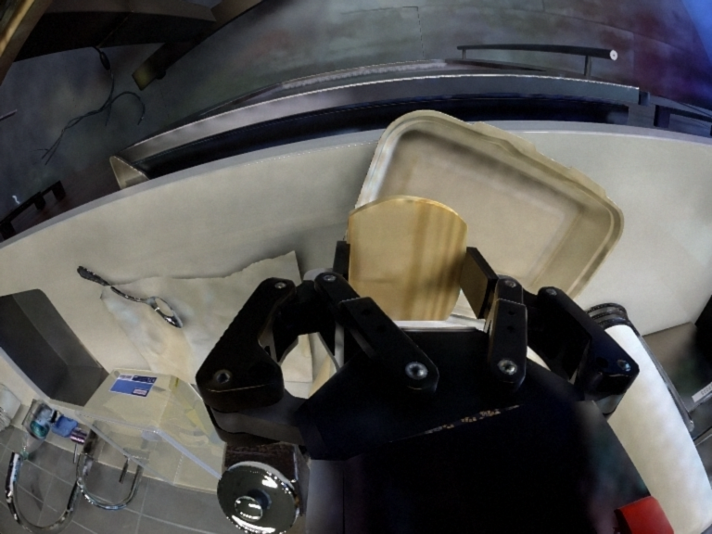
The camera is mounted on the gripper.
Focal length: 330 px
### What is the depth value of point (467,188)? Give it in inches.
Approximately 10.1 inches.

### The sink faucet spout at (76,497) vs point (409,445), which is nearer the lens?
Point (409,445) is nearer.

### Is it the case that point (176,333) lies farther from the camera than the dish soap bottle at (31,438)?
no

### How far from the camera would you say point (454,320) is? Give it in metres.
Maybe 0.281 metres.

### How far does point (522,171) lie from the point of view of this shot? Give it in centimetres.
Roughly 24.2 centimetres from the viewpoint.

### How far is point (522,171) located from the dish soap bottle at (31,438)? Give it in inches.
They're about 51.4 inches apart.

